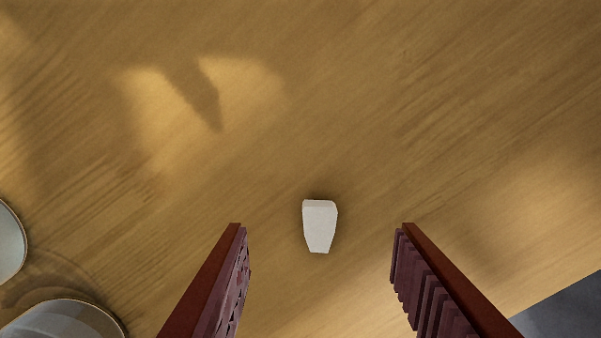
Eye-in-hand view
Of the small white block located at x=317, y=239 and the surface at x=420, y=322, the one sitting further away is the small white block located at x=317, y=239.
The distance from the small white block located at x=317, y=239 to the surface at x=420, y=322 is 3.7 inches.
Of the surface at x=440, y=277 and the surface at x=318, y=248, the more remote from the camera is the surface at x=318, y=248.
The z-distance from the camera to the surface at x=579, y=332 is 13.3 inches.
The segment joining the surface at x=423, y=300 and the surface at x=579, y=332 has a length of 18.2 inches.
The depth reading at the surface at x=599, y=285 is 13.8 inches.
